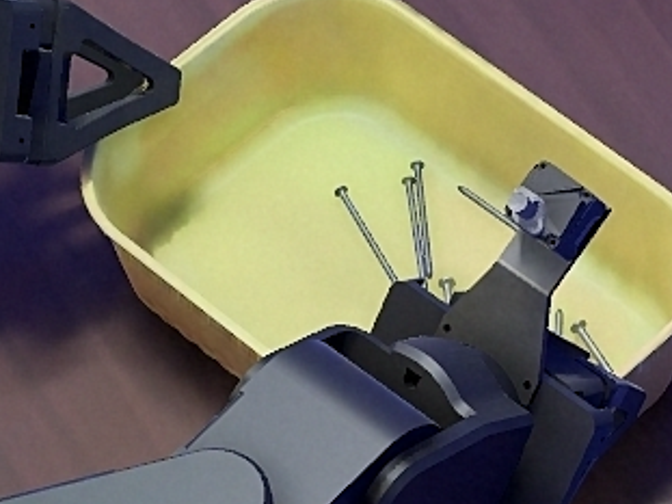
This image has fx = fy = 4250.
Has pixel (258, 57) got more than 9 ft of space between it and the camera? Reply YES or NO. NO.
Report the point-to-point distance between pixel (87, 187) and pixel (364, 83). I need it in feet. 0.5
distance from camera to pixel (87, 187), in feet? 5.7
